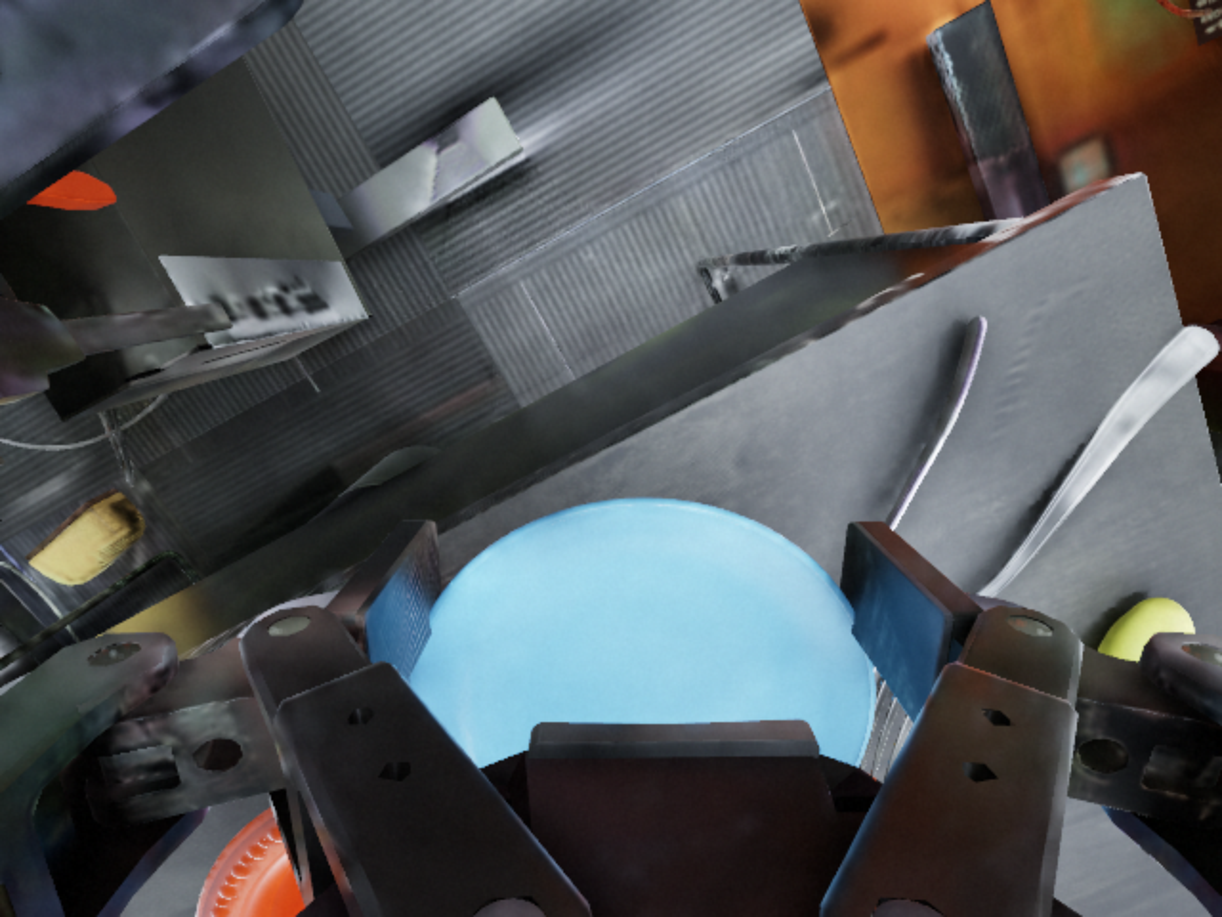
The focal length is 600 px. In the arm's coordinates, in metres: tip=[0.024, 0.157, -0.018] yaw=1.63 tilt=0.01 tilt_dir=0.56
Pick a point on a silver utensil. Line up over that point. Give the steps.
Silver utensil: at (969, 352)
Spot straight below the gripper: (627, 452)
Error right in the image: about 0.106 m
Error up in the image: about 0.036 m
Image right, in the arm's axes = (cos(yaw), sin(yaw)) = (cos(1.63), sin(1.63)) = (-0.059, 0.998)
Image up, in the arm's axes = (-sin(yaw), cos(yaw)) = (-0.998, -0.059)
Move = error right * image right + error up * image up = 0.106 * (-0.059, 0.998) + 0.036 * (-0.998, -0.059) = (-0.042, 0.104) m
Goal = tip + move = (0.024, 0.157) + (-0.042, 0.104) = (-0.018, 0.261) m
Distance to move = sqrt((-0.042)^2 + 0.104^2) = 0.112 m
Already lined up (within 0.02 m)? 0.112 >= 0.02, so no
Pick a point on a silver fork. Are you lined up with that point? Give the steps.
Silver fork: at (1180, 348)
Spot straight below the gripper: (627, 452)
Error right in the image: about 0.180 m
Error up in the image: about 0.035 m
Image right, in the arm's axes = (cos(yaw), sin(yaw)) = (cos(1.63), sin(1.63)) = (-0.059, 0.998)
Image up, in the arm's axes = (-sin(yaw), cos(yaw)) = (-0.998, -0.059)
Move = error right * image right + error up * image up = 0.180 * (-0.059, 0.998) + 0.035 * (-0.998, -0.059) = (-0.046, 0.178) m
Goal = tip + move = (0.024, 0.157) + (-0.046, 0.178) = (-0.022, 0.335) m
Distance to move = sqrt((-0.046)^2 + 0.178^2) = 0.184 m
Lined up (within 0.02 m)? 0.184 >= 0.02, so no
